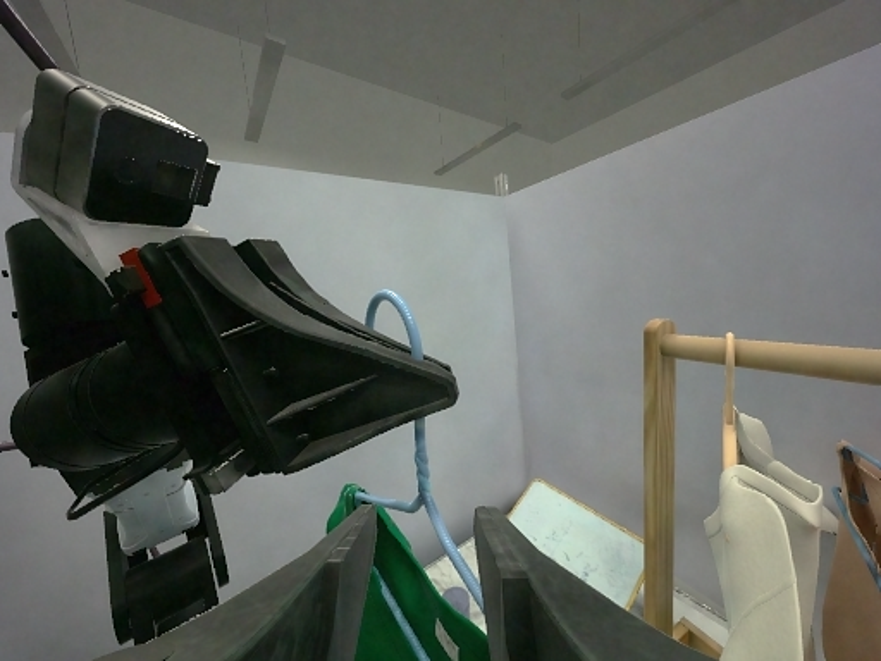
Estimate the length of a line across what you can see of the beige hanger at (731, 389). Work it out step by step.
Actual size ≈ 14.0 cm
Endpoints: (731, 332), (731, 466)
Apparent size = 466 - 332 = 134 px
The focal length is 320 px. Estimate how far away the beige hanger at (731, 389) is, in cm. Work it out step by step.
Distance = focal length × actual size / apparent size = 320 × 14.0 / 134 = 33.4 cm
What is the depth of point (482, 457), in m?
0.916
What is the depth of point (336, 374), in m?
0.140
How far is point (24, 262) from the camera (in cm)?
15.6
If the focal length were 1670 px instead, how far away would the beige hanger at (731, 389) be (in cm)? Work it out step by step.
Distance = focal length × actual size / apparent size = 1670 × 14.0 / 134 = 174.5 cm
